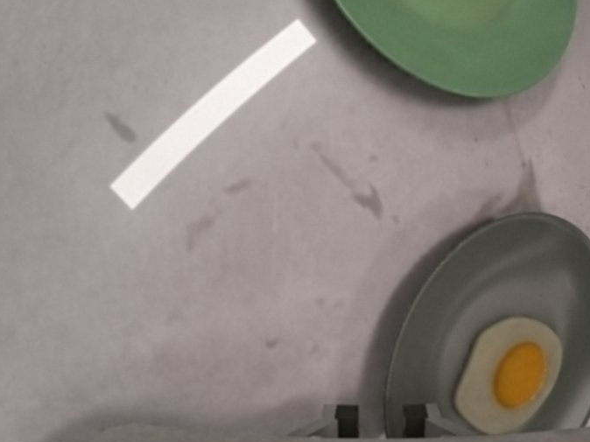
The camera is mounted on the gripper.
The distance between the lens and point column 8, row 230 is 18.2 cm.
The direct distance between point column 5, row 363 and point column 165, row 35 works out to 15.5 cm.
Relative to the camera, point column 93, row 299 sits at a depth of 19.5 cm.
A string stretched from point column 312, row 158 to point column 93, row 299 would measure 11.5 cm.
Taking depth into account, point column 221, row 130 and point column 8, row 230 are 10.1 cm apart.
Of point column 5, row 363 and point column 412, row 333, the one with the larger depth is point column 412, row 333.
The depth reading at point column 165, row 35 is 19.7 cm.
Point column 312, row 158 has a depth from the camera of 22.2 cm.
